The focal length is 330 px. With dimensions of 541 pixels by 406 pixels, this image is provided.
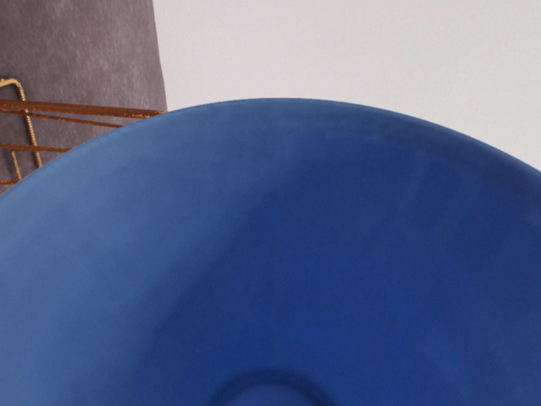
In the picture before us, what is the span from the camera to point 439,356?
6.6 centimetres

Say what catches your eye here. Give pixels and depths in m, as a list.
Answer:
- gold wire cup rack [90,109]: 0.226 m

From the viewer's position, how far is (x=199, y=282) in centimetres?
8.4

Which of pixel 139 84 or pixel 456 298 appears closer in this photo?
pixel 456 298

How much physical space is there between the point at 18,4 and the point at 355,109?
0.368m

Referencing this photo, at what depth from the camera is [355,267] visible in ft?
0.268

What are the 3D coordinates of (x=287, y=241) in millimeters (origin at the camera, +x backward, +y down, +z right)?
(-85, 10, 4)

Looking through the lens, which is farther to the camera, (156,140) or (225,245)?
(225,245)

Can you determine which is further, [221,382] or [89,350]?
[221,382]

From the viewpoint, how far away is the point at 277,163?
7.3cm

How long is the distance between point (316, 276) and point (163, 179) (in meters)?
0.048

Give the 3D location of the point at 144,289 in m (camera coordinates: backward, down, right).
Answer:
(-0.070, 0.019, -0.027)

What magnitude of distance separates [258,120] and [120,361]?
5.6cm

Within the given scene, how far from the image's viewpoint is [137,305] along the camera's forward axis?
0.069 metres

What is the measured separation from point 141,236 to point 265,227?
0.030 m

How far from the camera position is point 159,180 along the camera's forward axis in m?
0.065

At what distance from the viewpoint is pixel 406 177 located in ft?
0.210

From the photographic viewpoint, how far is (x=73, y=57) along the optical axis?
0.386 m
